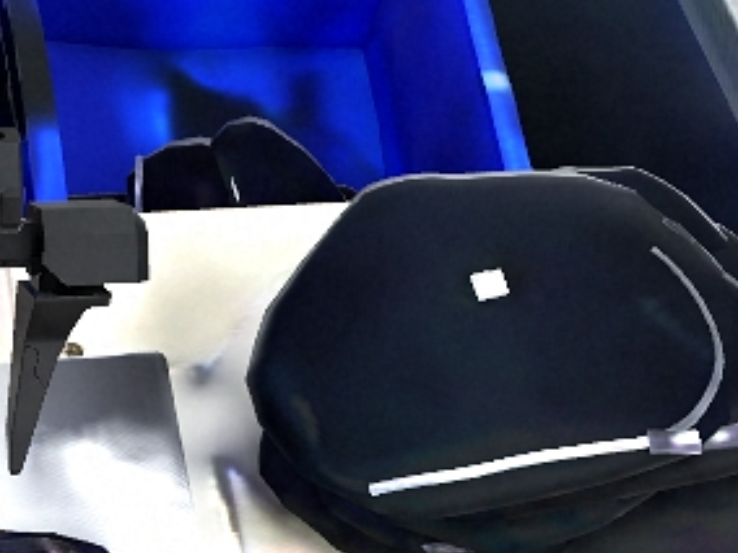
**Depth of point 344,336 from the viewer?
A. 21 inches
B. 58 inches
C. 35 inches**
C

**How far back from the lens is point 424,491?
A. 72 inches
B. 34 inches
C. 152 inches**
B

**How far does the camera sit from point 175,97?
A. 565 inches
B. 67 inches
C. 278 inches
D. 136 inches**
B

